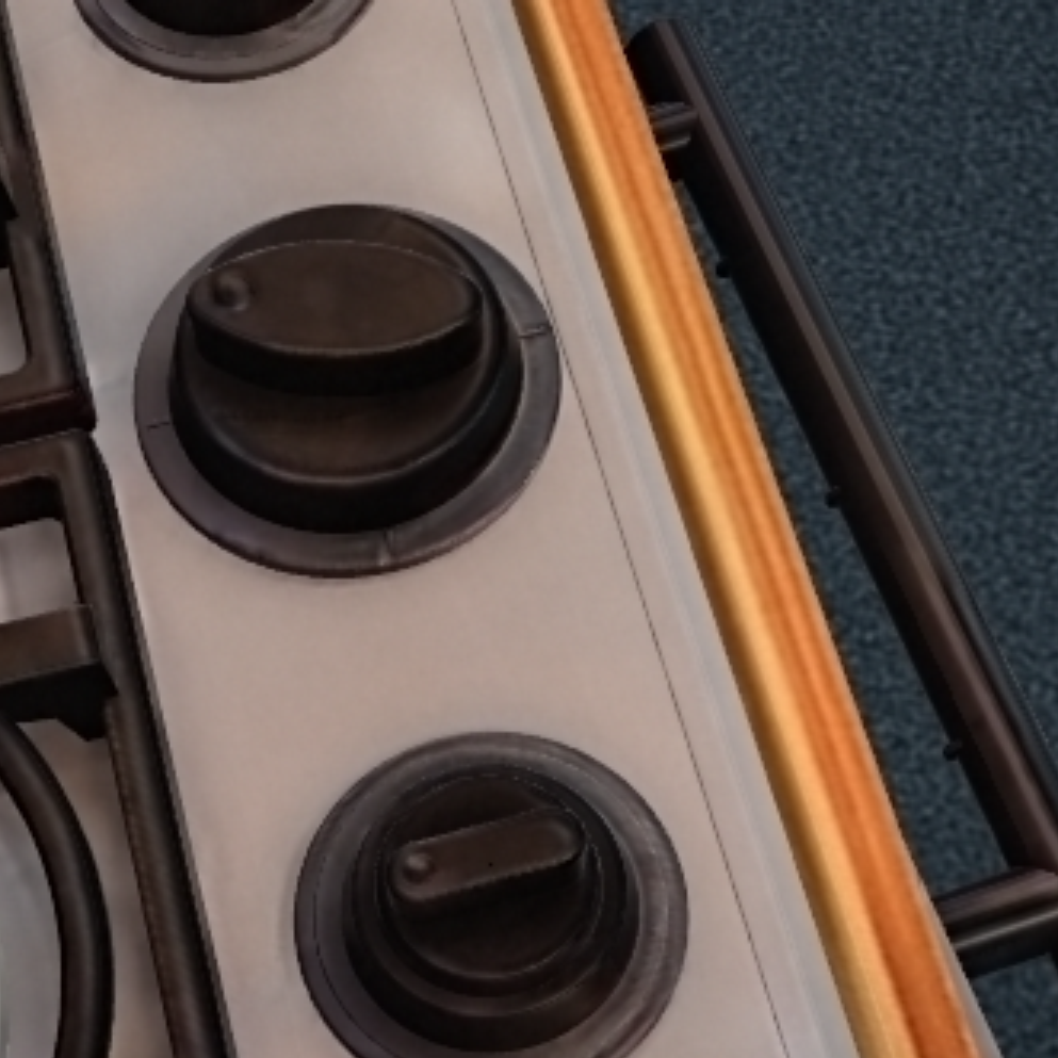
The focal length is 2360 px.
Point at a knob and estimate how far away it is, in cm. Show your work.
Pixel: (394, 356)
Edge pixels: (170, 369), (523, 369)
Span in the image = 523 - 170 = 353 px
Physical span ~ 4.9 cm
Depth = focal length * physical span / span in the image = 2360 * 4.9 / 353 = 32.8 cm
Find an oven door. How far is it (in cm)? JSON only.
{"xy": [1002, 922], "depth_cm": 37.2}
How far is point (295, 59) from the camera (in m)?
0.359
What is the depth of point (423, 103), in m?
0.356
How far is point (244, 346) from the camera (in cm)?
31.5
